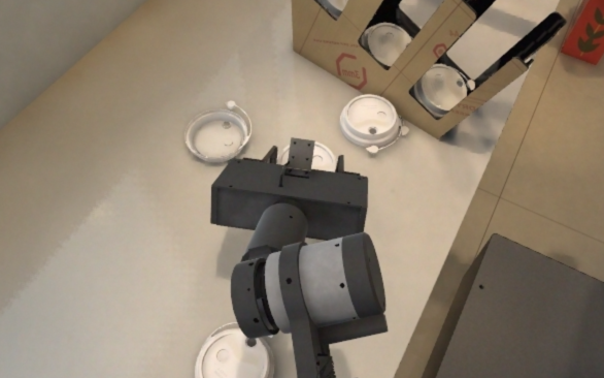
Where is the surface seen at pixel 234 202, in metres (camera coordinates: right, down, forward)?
(-0.067, 0.014, 0.509)

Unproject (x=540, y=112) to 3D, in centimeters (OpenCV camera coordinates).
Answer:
(87.7, -28.2, 179.8)

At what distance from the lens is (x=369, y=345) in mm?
592

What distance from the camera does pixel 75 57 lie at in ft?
2.738

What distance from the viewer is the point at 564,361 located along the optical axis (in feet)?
3.326

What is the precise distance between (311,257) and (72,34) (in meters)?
0.655

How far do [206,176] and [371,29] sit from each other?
32.8 cm

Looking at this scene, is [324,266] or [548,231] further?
[548,231]

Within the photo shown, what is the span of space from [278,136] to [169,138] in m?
0.161

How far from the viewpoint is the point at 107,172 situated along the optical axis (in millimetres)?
727

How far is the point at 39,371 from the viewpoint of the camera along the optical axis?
1.923 feet

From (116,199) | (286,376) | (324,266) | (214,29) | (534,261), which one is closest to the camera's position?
(324,266)

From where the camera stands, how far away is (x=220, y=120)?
773 mm

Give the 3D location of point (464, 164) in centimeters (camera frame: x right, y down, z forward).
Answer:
(23.9, -3.6, 72.7)

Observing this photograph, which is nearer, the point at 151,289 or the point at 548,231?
the point at 151,289

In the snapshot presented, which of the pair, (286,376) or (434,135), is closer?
(286,376)

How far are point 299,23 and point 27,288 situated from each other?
0.528 m

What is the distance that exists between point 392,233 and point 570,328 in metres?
0.643

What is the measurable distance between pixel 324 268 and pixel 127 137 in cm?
51.7

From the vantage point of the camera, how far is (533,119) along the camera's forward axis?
1.780 meters

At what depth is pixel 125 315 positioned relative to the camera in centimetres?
61.8

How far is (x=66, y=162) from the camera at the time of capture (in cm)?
73.7

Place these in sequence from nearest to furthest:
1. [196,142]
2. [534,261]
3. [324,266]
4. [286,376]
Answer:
1. [324,266]
2. [286,376]
3. [196,142]
4. [534,261]
